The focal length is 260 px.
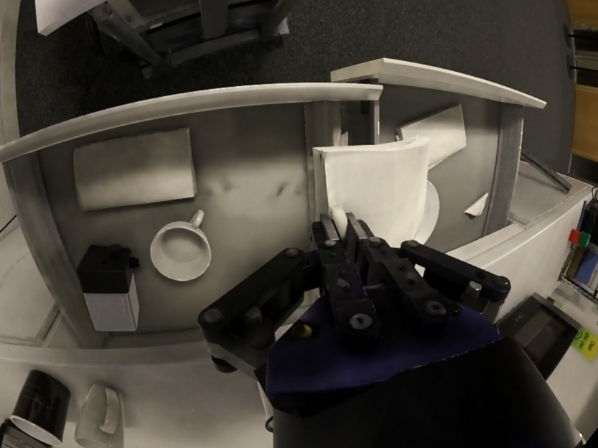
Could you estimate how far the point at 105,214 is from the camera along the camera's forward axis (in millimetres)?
358

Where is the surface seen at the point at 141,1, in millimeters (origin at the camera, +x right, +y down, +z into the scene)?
(-394, -551, 396)

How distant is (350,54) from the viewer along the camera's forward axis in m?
1.015

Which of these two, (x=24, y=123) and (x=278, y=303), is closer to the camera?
(x=278, y=303)

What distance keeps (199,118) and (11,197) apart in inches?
13.69

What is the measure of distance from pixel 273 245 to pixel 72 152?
0.398m

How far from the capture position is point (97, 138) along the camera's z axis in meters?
0.307

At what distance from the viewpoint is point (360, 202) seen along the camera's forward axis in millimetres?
163

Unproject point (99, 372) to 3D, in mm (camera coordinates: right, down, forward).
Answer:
(-275, 216, 248)

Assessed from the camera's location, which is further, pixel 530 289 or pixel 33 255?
pixel 530 289

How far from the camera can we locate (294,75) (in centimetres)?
98.7

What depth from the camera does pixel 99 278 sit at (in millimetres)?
319

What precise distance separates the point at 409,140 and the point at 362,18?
1.192 meters

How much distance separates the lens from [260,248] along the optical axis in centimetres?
47.6

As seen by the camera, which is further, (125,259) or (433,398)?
(125,259)

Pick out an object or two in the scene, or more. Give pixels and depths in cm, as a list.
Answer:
- brown mug [66, 397]: 22.5 cm
- plain mug [103, 404]: 22.1 cm
- white teacup [172, 258]: 41.4 cm

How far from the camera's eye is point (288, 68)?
968 mm

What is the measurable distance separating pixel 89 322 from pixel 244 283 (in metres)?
0.547
